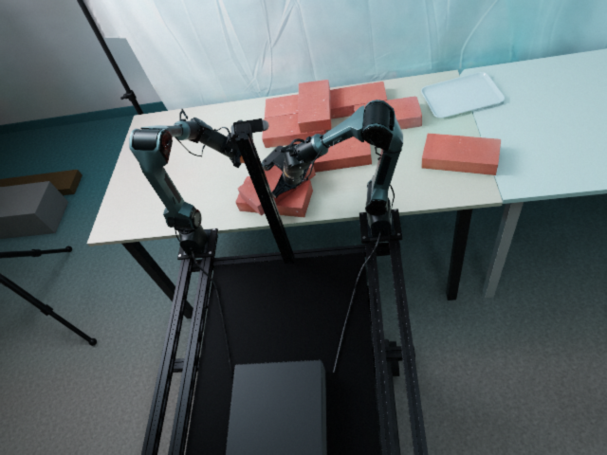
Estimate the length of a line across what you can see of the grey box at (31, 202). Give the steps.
True span ≈ 30.9 cm
Opposite edges: (30, 184), (35, 235)
Span in pixels = √((35 - 30)² + (235 - 184)²) = 51 px
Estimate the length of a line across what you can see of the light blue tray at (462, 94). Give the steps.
True span ≈ 26.3 cm
Opposite edges: (427, 104), (496, 85)
Span in pixels = √((496 - 427)² + (104 - 85)²) = 72 px
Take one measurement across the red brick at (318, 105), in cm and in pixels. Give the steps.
True span ≈ 12.5 cm
Opposite edges: (297, 106), (330, 105)
Span in pixels = √((330 - 297)² + (106 - 105)²) = 33 px
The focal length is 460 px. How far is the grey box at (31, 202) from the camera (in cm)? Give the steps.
Depth = focal length × true span / span in pixels = 460 × 30.9 / 51 = 278.7 cm
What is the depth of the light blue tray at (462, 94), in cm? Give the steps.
Depth = focal length × true span / span in pixels = 460 × 26.3 / 72 = 168.0 cm
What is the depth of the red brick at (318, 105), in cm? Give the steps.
Depth = focal length × true span / span in pixels = 460 × 12.5 / 33 = 174.2 cm
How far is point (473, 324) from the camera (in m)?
1.969
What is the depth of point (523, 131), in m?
1.573
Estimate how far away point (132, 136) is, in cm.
119.7
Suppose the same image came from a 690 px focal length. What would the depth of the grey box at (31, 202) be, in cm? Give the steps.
Depth = focal length × true span / span in pixels = 690 × 30.9 / 51 = 418.1 cm
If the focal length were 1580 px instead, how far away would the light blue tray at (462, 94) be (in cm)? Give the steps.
Depth = focal length × true span / span in pixels = 1580 × 26.3 / 72 = 577.1 cm
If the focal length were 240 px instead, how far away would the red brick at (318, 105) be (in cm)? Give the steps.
Depth = focal length × true span / span in pixels = 240 × 12.5 / 33 = 90.9 cm
